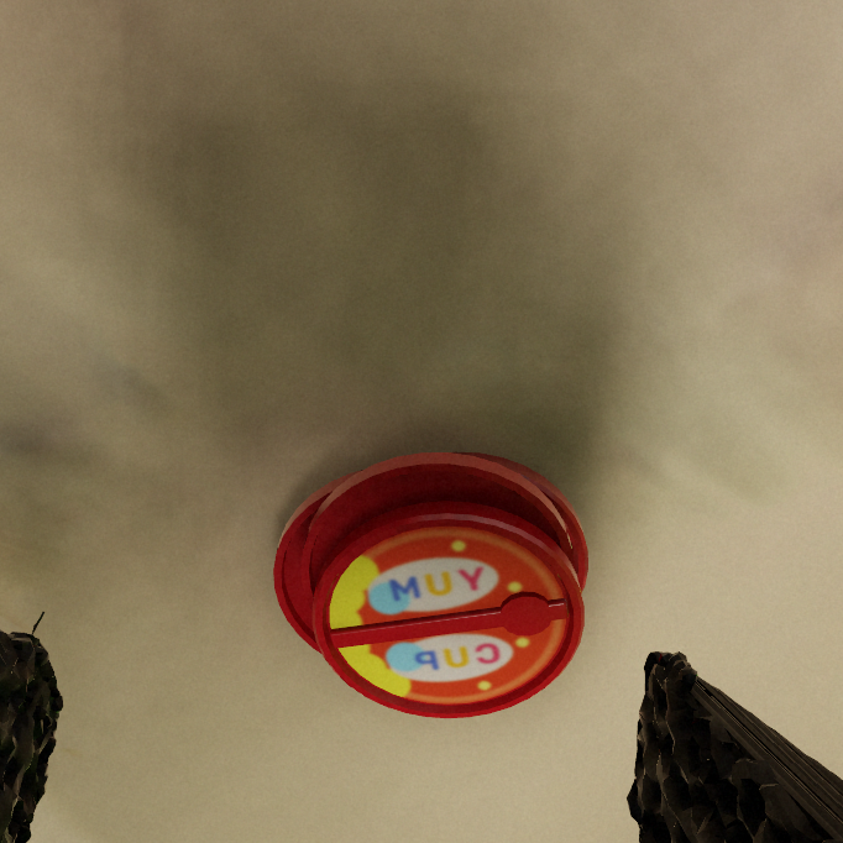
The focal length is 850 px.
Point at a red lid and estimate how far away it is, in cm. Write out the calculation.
Location: (417, 640)
Opposite edges: (313, 609), (584, 609)
Size in pixels = 584 − 313 = 271 px
Real size ≈ 4.9 cm
Depth = focal length × real size ÷ size in pixels = 850 × 4.9 ÷ 271 = 15.4 cm
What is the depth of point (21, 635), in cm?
9.3
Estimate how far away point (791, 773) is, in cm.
7.1
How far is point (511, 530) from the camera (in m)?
0.144
